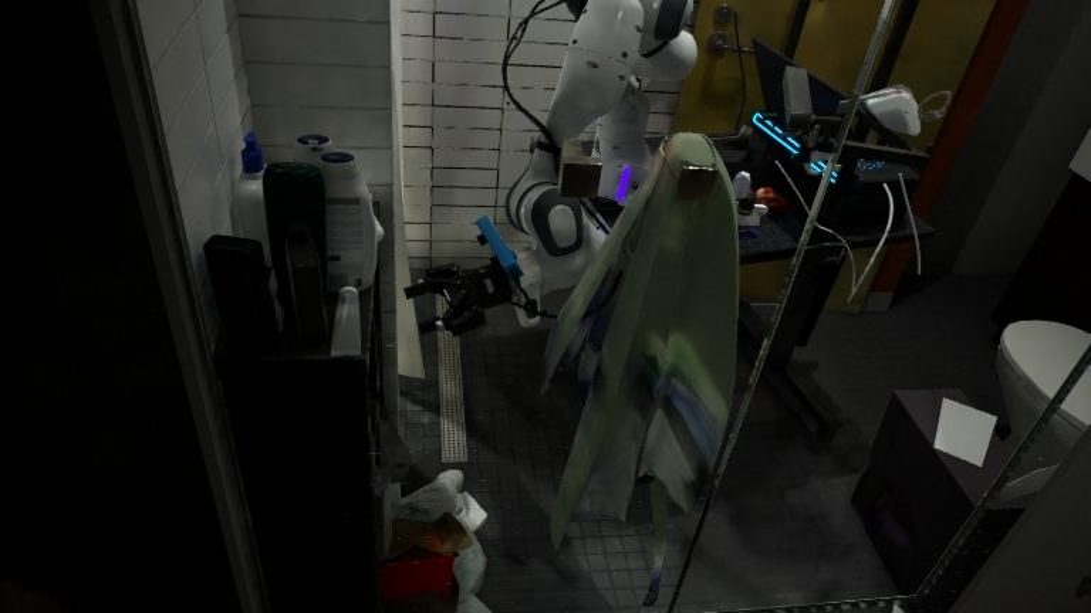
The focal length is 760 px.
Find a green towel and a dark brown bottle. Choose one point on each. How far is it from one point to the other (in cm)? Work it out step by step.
Green towel: at (651, 351), depth ≈ 129.6 cm
Dark brown bottle: at (304, 263), depth ≈ 100.5 cm
Difference across the image ≈ 51.7 cm
Depth difference = 129.6 − 100.5 = 29.1 cm
Straight-line distance = √(difference across the image² + depth difference²) = √(51.7² + 29.1²) = 59.3 cm
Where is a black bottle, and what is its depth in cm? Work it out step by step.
Position in the image: (243, 317)
Edge pixels: (230, 235), (250, 337)
Span in the image = √((250 − 230)² + (337 − 235)²) = 104 px
Actual span ≈ 14.6 cm
Distance from the camera = focal length × actual span / span in the image = 760 × 14.6 / 104 = 106.7 cm
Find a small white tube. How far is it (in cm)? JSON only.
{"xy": [347, 319], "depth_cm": 110.6}
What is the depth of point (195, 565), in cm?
186.5
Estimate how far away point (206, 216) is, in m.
1.017
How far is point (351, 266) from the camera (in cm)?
116.9
